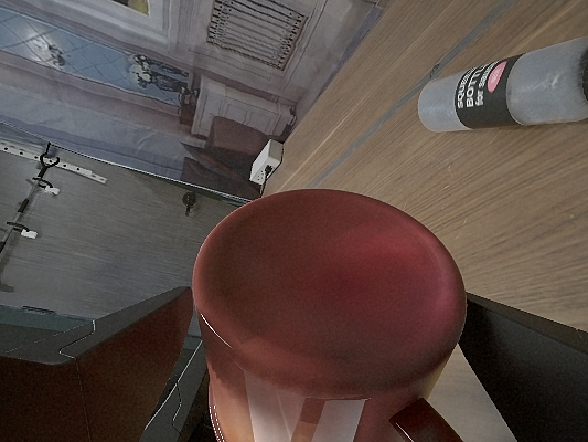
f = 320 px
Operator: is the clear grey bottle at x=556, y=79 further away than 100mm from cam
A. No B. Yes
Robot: B
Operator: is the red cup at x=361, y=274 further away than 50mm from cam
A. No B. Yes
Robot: B
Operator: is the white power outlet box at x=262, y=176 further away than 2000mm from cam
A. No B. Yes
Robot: A
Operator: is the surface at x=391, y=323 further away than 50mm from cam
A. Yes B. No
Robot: A
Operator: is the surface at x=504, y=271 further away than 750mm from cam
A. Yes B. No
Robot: B
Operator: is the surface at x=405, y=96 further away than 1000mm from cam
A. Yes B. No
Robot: B
